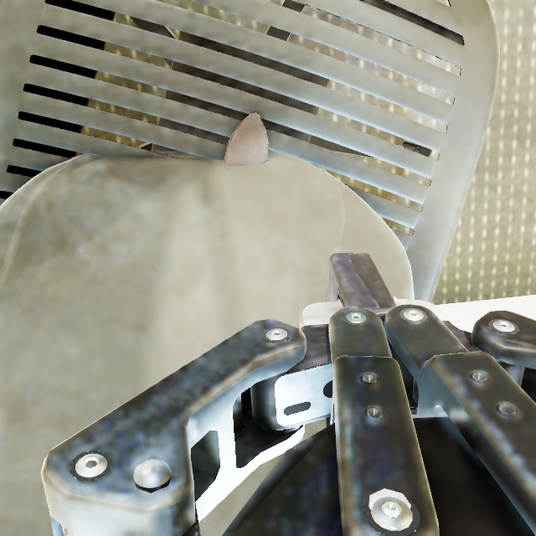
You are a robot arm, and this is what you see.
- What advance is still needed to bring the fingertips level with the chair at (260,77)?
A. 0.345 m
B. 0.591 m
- A. 0.345 m
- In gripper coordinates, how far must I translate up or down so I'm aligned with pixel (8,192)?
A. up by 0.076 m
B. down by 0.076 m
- B. down by 0.076 m
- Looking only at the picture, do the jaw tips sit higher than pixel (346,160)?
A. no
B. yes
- A. no
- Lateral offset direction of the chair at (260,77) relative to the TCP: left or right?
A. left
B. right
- A. left
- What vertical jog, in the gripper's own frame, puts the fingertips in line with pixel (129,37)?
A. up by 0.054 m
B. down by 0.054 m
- A. up by 0.054 m
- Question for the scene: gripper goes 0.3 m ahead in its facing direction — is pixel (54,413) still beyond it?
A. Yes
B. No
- B. No
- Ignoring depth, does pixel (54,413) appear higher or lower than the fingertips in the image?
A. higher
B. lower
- B. lower
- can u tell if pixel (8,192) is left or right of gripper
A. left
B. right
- A. left
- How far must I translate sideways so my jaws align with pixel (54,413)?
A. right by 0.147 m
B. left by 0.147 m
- B. left by 0.147 m
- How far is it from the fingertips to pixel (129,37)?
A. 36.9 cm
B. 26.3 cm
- A. 36.9 cm
